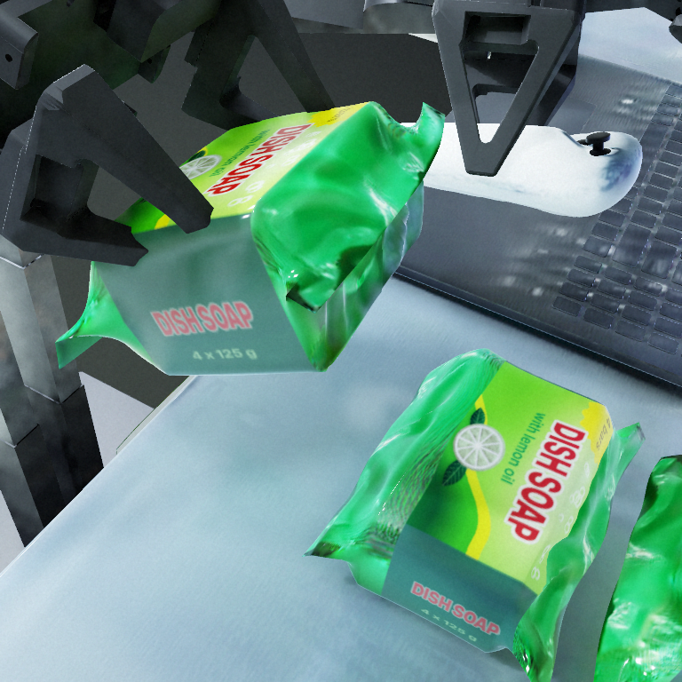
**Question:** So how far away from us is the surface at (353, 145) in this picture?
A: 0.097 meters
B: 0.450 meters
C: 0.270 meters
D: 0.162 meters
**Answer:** C: 0.270 meters

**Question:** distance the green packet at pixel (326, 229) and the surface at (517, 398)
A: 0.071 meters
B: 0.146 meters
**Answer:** B: 0.146 meters

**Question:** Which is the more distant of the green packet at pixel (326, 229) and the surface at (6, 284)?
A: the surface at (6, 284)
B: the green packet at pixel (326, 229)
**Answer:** A: the surface at (6, 284)

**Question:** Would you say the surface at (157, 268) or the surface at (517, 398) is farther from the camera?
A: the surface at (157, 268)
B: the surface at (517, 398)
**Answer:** B: the surface at (517, 398)

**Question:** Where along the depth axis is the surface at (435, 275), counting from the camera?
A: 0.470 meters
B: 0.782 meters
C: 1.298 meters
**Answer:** A: 0.470 meters

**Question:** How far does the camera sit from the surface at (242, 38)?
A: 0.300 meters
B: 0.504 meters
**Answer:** A: 0.300 meters

